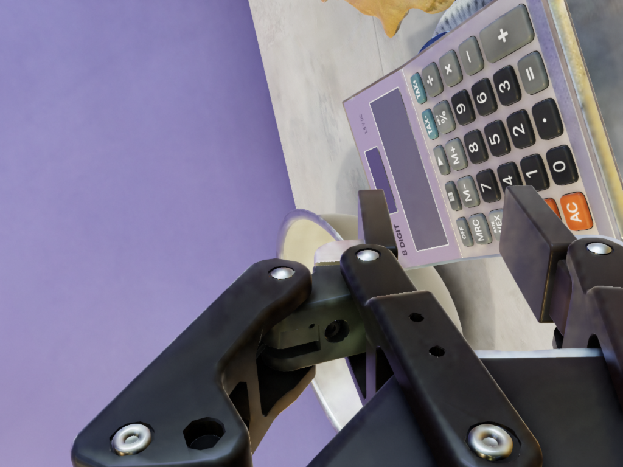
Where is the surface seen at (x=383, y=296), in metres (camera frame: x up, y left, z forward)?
(-0.011, -0.013, 0.102)

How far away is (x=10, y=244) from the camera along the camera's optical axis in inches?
20.77

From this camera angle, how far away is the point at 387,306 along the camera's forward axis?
9.9 cm

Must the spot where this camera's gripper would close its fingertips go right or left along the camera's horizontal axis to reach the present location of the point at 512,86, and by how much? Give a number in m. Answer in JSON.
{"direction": "right", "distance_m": 0.040}

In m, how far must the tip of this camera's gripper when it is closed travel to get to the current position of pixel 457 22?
0.173

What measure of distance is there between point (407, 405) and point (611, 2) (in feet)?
0.697

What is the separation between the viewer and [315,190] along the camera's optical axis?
1.840 ft

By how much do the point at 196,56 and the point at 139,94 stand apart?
68 mm

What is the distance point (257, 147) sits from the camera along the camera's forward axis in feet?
2.006

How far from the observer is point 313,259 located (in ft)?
1.577

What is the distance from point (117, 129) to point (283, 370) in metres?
0.483

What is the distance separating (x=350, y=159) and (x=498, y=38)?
25.4 centimetres

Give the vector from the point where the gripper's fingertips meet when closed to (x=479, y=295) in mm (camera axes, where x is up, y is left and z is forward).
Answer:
(-43, -68, 200)

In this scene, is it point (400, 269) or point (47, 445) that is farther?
point (47, 445)

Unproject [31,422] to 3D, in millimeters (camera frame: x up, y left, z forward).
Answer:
(-177, 262, 551)

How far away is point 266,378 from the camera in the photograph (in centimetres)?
12.4

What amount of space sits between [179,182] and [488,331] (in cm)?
34.1

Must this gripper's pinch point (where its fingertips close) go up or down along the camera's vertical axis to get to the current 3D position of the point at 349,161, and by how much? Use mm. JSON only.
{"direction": "up", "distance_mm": 54}

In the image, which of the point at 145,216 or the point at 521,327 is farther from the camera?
the point at 145,216

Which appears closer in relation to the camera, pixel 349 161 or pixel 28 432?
pixel 349 161

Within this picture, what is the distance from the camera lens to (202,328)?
0.338 ft

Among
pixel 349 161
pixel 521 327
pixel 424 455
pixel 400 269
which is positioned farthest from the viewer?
pixel 349 161

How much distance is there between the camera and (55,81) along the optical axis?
529 mm

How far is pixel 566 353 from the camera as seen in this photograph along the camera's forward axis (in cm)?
9.7

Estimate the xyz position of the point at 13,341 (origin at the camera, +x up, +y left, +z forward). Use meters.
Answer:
(-0.099, 0.273, 0.537)

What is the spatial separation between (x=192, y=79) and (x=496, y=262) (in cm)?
36.5

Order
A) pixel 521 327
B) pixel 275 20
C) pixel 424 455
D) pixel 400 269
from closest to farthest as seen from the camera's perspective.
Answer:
pixel 424 455, pixel 400 269, pixel 521 327, pixel 275 20
